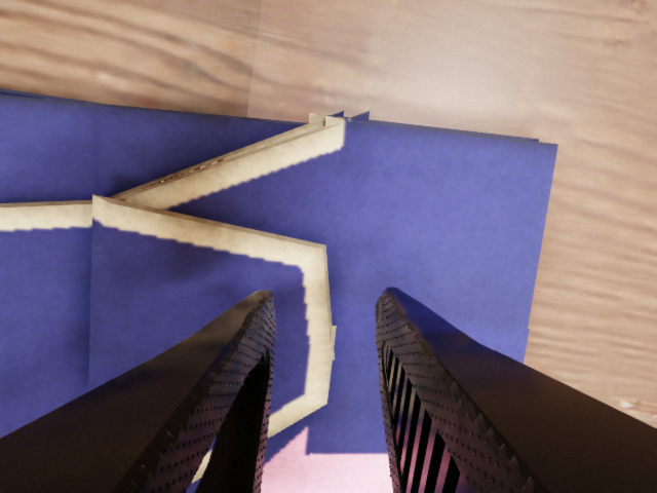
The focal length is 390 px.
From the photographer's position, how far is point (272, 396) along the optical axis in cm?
12.8

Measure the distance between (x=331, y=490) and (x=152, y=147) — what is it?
0.133 m

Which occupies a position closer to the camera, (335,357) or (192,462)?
(192,462)

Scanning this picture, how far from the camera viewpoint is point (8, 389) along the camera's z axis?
0.413 feet

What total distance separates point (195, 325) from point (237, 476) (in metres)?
0.059

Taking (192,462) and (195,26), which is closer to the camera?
(192,462)

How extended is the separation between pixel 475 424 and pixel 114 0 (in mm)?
154

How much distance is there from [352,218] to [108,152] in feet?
0.262

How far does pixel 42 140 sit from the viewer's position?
0.120 metres

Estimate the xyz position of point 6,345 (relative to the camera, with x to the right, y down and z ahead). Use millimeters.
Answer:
(-102, 31, 124)

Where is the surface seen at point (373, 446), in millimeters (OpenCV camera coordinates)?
(16, 72, 141)

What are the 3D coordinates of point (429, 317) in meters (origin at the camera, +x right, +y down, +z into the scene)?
(0.018, 0.013, 0.070)

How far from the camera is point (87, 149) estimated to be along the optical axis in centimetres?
12.2

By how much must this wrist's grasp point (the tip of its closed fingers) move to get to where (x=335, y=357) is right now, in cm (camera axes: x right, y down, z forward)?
(0.3, 2.2, 3.7)

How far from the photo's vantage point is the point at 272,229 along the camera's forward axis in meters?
0.125

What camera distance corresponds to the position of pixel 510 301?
0.141 metres

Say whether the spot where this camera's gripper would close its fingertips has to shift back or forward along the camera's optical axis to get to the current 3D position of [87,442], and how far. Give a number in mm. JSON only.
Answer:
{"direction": "back", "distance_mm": 61}

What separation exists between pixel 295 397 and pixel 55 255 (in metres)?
0.088

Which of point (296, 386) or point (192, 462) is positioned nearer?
point (192, 462)

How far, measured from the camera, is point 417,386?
0.058m

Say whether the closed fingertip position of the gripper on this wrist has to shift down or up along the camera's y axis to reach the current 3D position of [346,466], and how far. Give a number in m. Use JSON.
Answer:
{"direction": "down", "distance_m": 0.063}

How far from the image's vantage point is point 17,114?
0.118 m

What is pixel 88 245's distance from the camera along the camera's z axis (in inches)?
4.83

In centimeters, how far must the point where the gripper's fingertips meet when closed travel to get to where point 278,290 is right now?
3.1
